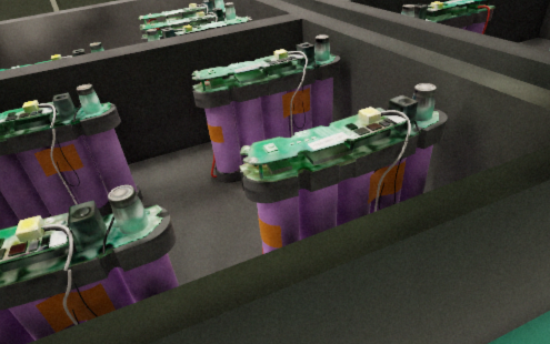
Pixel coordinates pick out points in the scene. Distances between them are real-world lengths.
Going straight from the spot at (x=398, y=145) to the spot at (x=282, y=4) covers 27.6 centimetres.
The spot at (x=495, y=194) is at a depth of 12.8 centimetres.
Out of the spot at (x=253, y=269) and the spot at (x=16, y=180), the one further from the camera is the spot at (x=16, y=180).
In this image, the depth of the spot at (x=135, y=271) is roughly 15.1 centimetres.
The spot at (x=282, y=4) is at a depth of 40.4 centimetres.
Comparing the spot at (x=398, y=145) and the spot at (x=179, y=243), the smaller distance from the camera belongs to the spot at (x=398, y=145).
The direct distance between the spot at (x=135, y=271) and the spot at (x=179, y=243) works out to 10.5 centimetres.
